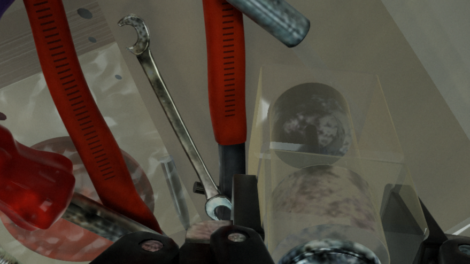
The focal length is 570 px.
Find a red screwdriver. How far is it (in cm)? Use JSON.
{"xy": [37, 178], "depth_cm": 18.3}
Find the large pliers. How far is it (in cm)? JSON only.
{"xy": [54, 41], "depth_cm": 17.1}
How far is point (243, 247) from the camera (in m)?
0.122
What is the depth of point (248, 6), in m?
0.167
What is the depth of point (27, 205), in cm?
18.4
